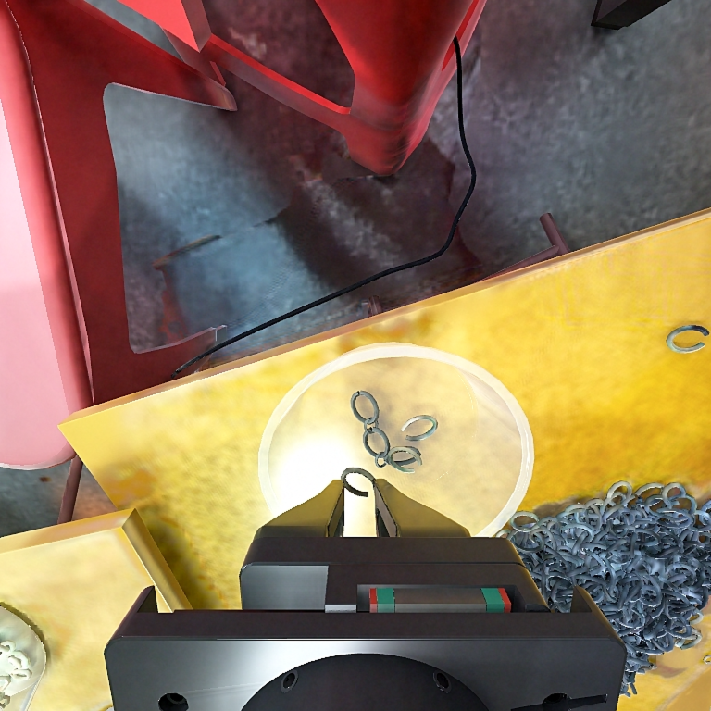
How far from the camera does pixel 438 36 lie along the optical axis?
0.228 metres

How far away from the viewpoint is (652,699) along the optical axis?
304 millimetres

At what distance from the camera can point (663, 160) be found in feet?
1.983

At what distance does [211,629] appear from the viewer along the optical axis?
0.074m

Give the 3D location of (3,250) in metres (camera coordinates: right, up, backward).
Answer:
(-0.257, 0.077, -0.283)

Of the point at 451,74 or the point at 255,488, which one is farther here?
the point at 451,74

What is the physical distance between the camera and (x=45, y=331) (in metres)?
0.307

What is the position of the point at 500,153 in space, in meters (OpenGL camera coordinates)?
(0.225, 0.314, -0.601)

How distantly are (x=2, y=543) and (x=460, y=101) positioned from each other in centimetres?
45.9

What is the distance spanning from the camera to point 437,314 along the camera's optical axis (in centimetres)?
18.2

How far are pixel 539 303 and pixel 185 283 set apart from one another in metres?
0.638

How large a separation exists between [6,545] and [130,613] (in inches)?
7.66

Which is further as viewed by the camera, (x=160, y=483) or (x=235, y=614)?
(x=160, y=483)

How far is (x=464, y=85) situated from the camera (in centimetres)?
56.7

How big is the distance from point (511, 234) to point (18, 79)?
0.622 metres

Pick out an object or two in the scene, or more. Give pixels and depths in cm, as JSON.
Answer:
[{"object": "linked grey metal rings", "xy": [376, 406], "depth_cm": 19.0}]

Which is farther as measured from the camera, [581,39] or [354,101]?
[581,39]

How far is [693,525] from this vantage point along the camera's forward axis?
0.768 feet
